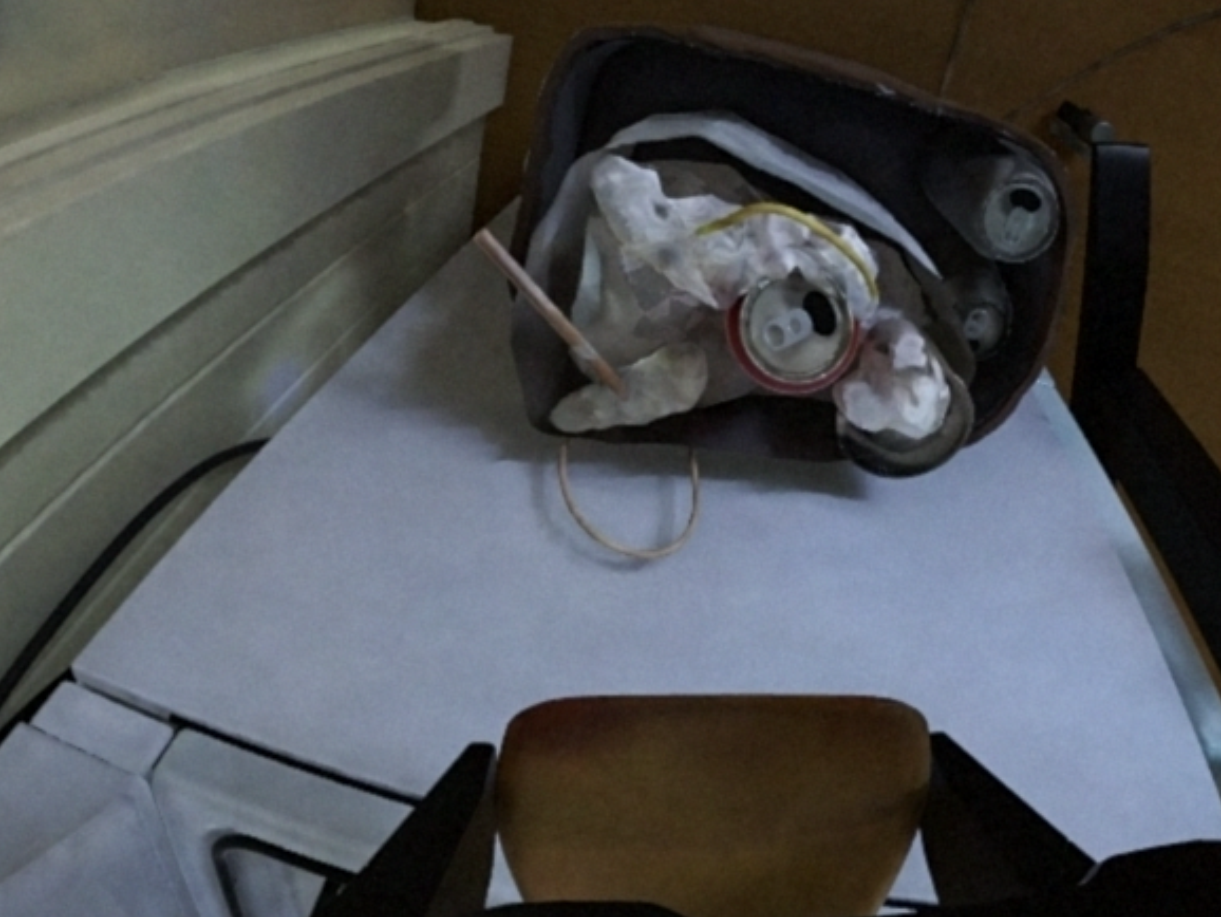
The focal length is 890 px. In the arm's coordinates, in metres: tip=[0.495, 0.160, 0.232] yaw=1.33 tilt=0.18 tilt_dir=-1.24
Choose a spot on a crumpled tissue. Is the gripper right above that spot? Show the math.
Crumpled tissue: at (598, 408)
Where the gripper would land: (751, 238)
Offset right in the image ≈ -0.072 m
Offset up in the image ≈ -0.095 m
Image right, in the arm's axes = (cos(yaw), sin(yaw)) = (cos(1.33), sin(1.33)) = (0.238, 0.971)
Image up, in the arm's axes = (-sin(yaw), cos(yaw)) = (-0.971, 0.238)
Move = offset right × image right + offset up × image up = -0.072 × (0.238, 0.971) + (-0.095) × (-0.971, 0.238) = (0.075, -0.093) m
Goal = tip + move = (0.495, 0.160) + (0.075, -0.093) = (0.570, 0.067) m
Distance to move = √(0.075² + (-0.093)²) = 0.119 m
Lined up (within 0.02 m)? 0.119 ≥ 0.02, so no
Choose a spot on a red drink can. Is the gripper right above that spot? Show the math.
Red drink can: at (784, 334)
Where the gripper would land: (751, 238)
Offset right in the image ≈ 0.018 m
Offset up in the image ≈ -0.040 m
Image right, in the arm's axes = (cos(yaw), sin(yaw)) = (cos(1.33), sin(1.33)) = (0.238, 0.971)
Image up, in the arm's axes = (-sin(yaw), cos(yaw)) = (-0.971, 0.238)
Move = offset right × image right + offset up × image up = 0.018 × (0.238, 0.971) + (-0.040) × (-0.971, 0.238) = (0.043, 0.008) m
Goal = tip + move = (0.495, 0.160) + (0.043, 0.008) = (0.538, 0.168) m
Distance to move = √(0.043² + 0.008²) = 0.044 m
Lined up (within 0.02 m)? 0.044 ≥ 0.02, so no
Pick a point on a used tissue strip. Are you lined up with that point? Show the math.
Used tissue strip: at (641, 227)
Where the gripper would land: (751, 238)
Offset right in the image ≈ -0.046 m
Offset up in the image ≈ 0.014 m
Image right, in the arm's axes = (cos(yaw), sin(yaw)) = (cos(1.33), sin(1.33)) = (0.238, 0.971)
Image up, in the arm's axes = (-sin(yaw), cos(yaw)) = (-0.971, 0.238)
Move = offset right × image right + offset up × image up = -0.046 × (0.238, 0.971) + 0.014 × (-0.971, 0.238) = (-0.025, -0.041) m
Goal = tip + move = (0.495, 0.160) + (-0.025, -0.041) = (0.470, 0.119) m
Distance to move = √((-0.025)² + (-0.041)²) = 0.048 m
Lined up (within 0.02 m)? 0.048 ≥ 0.02, so no
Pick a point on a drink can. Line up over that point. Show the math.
Drink can: at (996, 227)
Where the gripper would land: (751, 238)
Offset right in the image ≈ 0.148 m
Offset up in the image ≈ -0.018 m
Image right, in the arm's axes = (cos(yaw), sin(yaw)) = (cos(1.33), sin(1.33)) = (0.238, 0.971)
Image up, in the arm's axes = (-sin(yaw), cos(yaw)) = (-0.971, 0.238)
Move = offset right × image right + offset up × image up = 0.148 × (0.238, 0.971) + (-0.018) × (-0.971, 0.238) = (0.053, 0.139) m
Goal = tip + move = (0.495, 0.160) + (0.053, 0.139) = (0.548, 0.299) m
Distance to move = √(0.053² + 0.139²) = 0.149 m
Lined up to begin with (within 0.02 m)? 0.149 ≥ 0.02, so no
